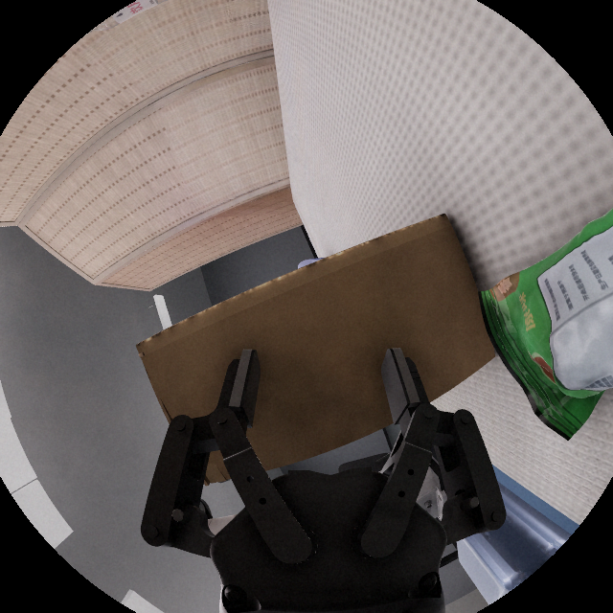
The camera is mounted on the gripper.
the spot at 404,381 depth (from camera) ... 4.1 inches.
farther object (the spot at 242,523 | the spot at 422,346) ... The spot at 422,346.
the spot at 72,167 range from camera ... 15.3 inches.
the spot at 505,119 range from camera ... 2.6 inches.
